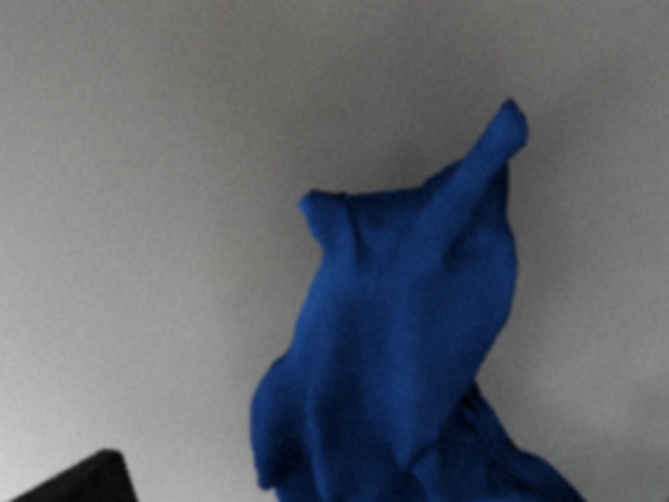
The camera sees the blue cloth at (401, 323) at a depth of 9.0 centimeters.
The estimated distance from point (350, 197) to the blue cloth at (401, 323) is 2.3 centimeters.
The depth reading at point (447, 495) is 10.0 centimeters.
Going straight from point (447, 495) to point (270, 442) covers 3.0 centimeters.
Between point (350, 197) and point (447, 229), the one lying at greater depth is point (350, 197).
